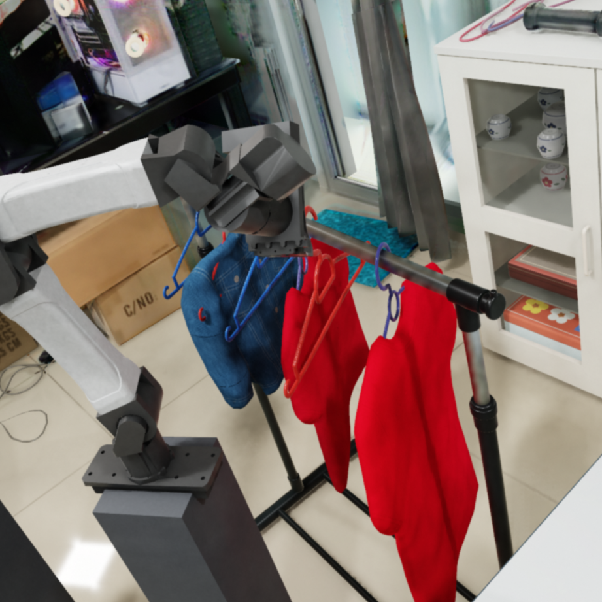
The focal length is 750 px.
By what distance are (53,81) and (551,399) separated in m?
1.782

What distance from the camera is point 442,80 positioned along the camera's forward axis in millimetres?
1712

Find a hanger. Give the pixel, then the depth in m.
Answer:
(298, 350), 0.969 m

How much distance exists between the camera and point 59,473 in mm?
2245

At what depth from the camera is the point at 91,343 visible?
906 mm

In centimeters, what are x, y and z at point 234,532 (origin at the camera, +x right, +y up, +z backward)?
(-10.0, -34.6, -112.6)

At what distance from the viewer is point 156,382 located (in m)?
1.002

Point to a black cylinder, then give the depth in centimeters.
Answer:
[538,13], 153.5 centimeters

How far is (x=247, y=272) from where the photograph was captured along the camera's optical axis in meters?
1.378

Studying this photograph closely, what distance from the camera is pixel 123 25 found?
2334 millimetres

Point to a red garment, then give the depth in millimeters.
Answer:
(407, 374), 1041 millimeters

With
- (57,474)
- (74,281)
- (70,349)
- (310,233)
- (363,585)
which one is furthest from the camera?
(74,281)

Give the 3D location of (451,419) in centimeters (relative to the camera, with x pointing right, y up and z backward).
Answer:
(26.5, -20.8, -132.7)

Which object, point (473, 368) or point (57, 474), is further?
point (57, 474)

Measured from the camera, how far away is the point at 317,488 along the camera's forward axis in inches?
76.57

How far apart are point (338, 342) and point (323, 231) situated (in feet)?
1.039

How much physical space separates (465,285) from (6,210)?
1.683ft

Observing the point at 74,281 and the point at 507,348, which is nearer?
the point at 507,348

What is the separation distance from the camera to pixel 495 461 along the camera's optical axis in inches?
40.45

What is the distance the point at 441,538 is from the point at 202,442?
426mm
